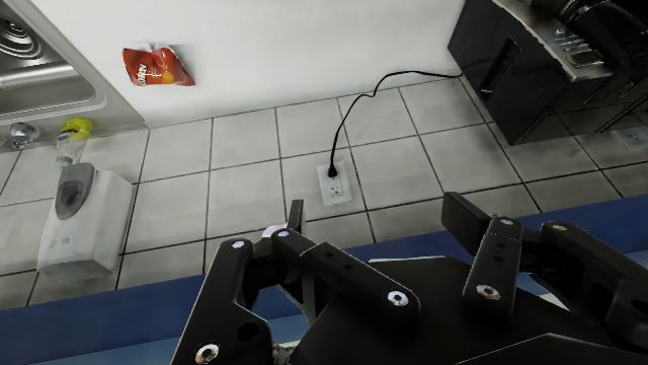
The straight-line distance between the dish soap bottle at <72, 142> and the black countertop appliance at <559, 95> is one thousand one hundred nineteen millimetres.
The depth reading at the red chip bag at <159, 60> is six hundred six millimetres.
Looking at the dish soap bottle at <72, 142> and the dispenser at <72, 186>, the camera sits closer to the dispenser.
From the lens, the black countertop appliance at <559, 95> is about four hundred forty-nine millimetres away.
